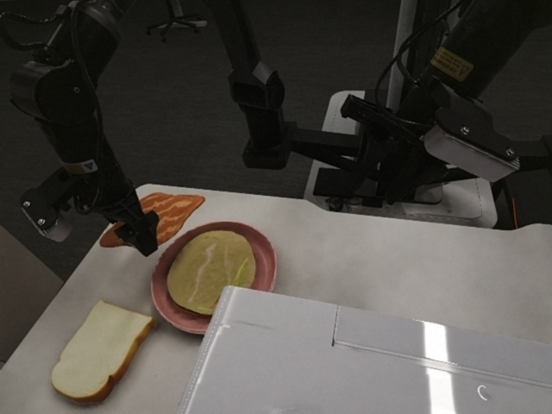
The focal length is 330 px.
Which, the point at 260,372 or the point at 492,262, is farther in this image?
the point at 492,262

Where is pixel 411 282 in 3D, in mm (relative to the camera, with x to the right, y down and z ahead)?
(217, 121, 531)

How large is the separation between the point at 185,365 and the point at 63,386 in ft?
0.544

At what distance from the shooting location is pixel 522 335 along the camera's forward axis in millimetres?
459

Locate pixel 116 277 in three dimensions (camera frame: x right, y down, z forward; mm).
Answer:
(-290, 127, 603)

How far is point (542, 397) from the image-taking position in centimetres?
19.4

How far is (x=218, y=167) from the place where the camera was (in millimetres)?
1971

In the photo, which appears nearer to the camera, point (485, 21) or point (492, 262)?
point (485, 21)

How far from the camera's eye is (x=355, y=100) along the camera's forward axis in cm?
33.5

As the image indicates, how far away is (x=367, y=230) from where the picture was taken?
610 millimetres

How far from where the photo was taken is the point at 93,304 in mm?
568

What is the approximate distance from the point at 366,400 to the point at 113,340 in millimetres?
427

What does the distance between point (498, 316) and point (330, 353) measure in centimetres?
38.7

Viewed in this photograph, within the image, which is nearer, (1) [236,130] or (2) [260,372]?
(2) [260,372]

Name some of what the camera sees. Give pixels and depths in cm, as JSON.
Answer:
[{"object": "bread slice", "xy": [118, 339], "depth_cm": 49.8}, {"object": "lettuce leaf", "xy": [200, 291], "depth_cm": 53.4}]

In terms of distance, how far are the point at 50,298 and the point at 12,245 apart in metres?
0.313

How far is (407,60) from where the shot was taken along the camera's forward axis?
2.191ft

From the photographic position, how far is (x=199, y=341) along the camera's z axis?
50.4cm
